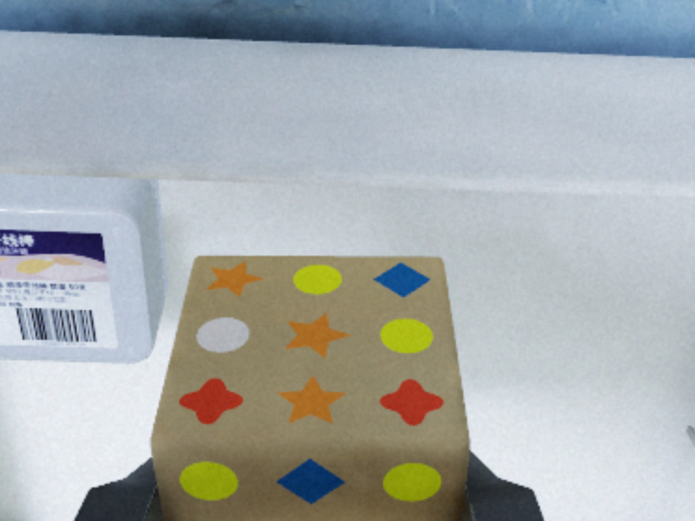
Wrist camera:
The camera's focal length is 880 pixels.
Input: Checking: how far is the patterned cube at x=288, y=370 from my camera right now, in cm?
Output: 16.4 cm
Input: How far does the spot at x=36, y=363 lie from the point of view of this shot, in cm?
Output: 32.8 cm
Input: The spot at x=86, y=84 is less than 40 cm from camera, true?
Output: yes
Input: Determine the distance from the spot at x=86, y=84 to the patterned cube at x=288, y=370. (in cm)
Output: 9.6 cm
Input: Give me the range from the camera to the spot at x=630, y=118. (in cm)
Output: 21.1 cm
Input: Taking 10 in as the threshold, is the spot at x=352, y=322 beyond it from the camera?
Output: no
